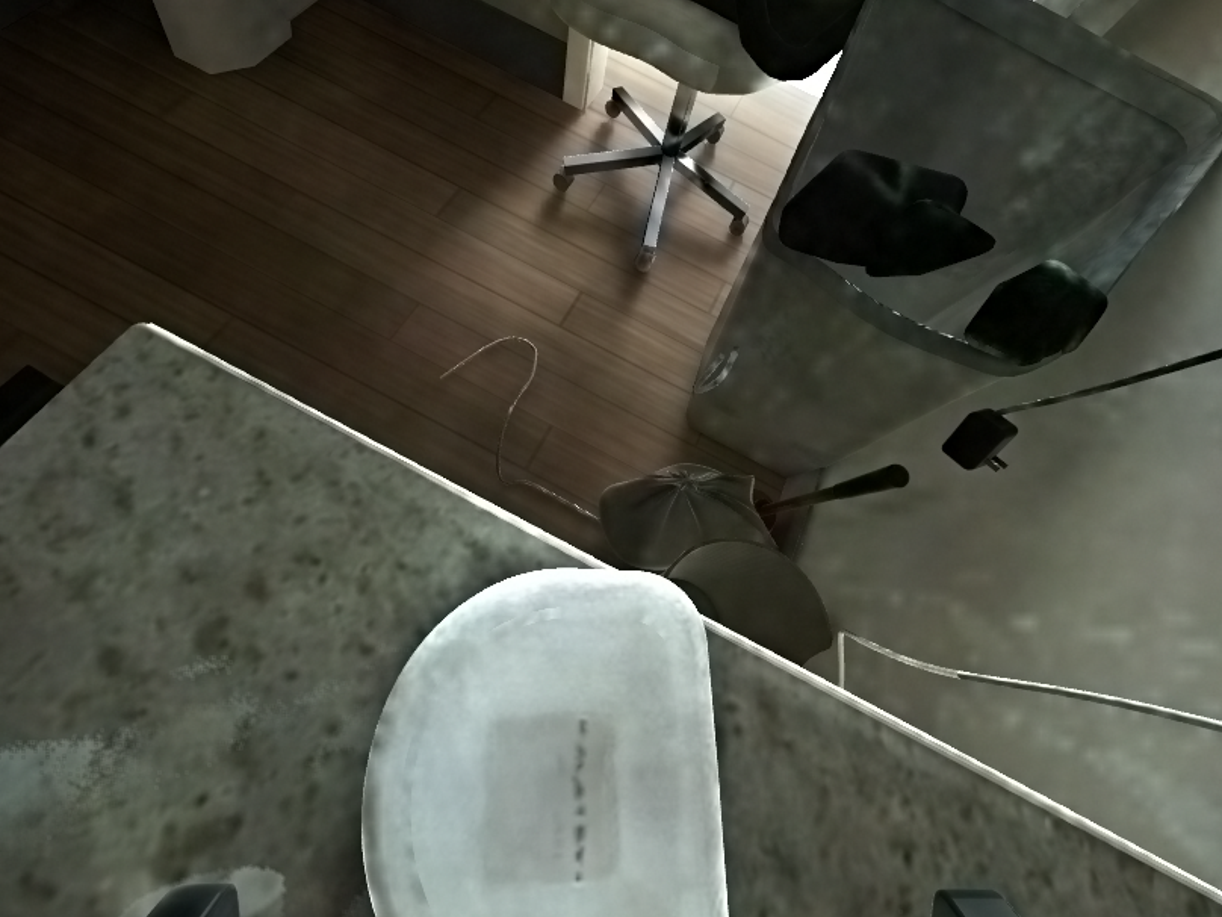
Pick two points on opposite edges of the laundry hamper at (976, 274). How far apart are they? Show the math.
Physical size ≈ 38.0 cm
Edge pixels: (786, 174), (1088, 334)
Apparent size = √((1088 − 786)² + (334 − 174)²) = 342 px
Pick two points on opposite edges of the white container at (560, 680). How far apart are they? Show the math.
Physical size ≈ 6.3 cm
Edge pixels: (361, 832), (719, 806)
Apparent size = √((719 − 361)² + (832 − 806)²) = 359 px
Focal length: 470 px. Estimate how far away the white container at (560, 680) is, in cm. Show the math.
Distance from the camera = focal length × physical size / apparent size = 470 × 6.3 / 359 = 8.2 cm
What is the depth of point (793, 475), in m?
1.101
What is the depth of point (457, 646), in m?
0.089
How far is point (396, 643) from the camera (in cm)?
11.3
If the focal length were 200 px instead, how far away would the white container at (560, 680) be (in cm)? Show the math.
Distance from the camera = focal length × physical size / apparent size = 200 × 6.3 / 359 = 3.5 cm
